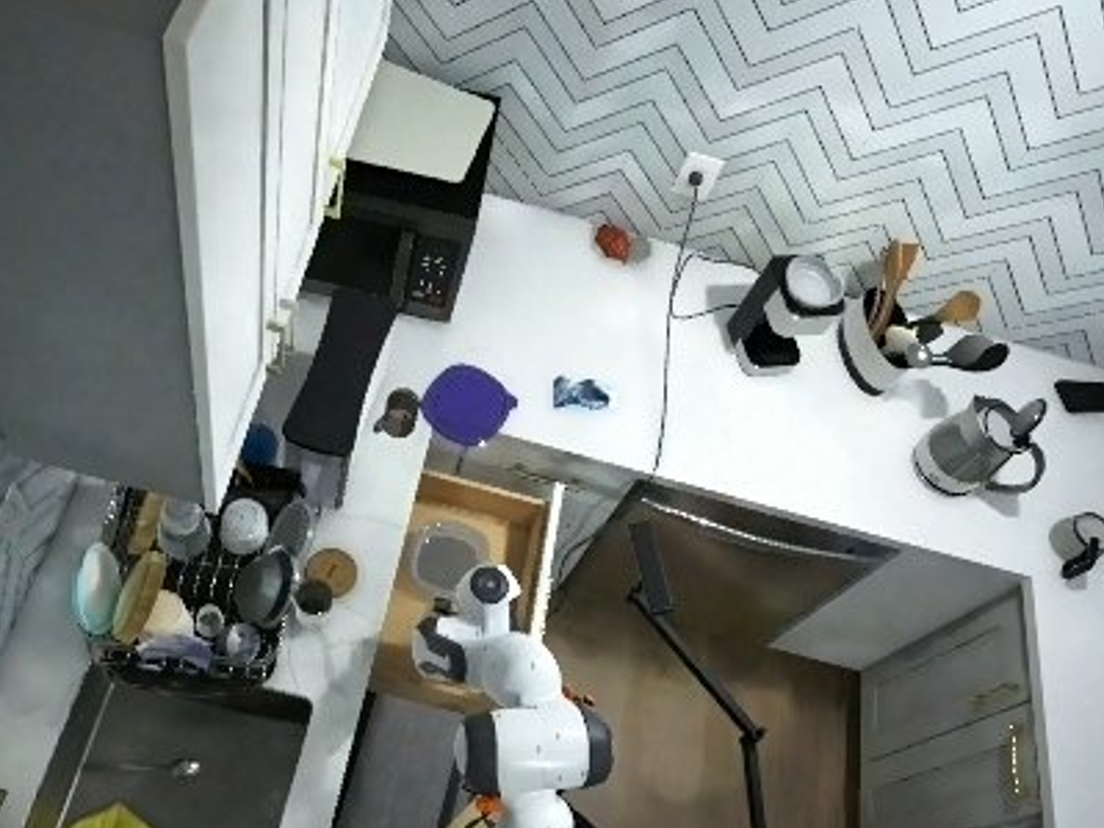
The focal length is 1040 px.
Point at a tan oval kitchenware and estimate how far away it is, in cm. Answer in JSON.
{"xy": [131, 621], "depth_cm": 168.1}
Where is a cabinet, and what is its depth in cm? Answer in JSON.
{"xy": [900, 688], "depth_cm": 272.8}
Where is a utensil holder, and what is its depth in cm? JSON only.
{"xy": [864, 347], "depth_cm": 237.3}
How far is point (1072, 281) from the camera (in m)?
2.37
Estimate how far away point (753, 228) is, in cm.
243.0
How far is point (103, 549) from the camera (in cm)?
178.6
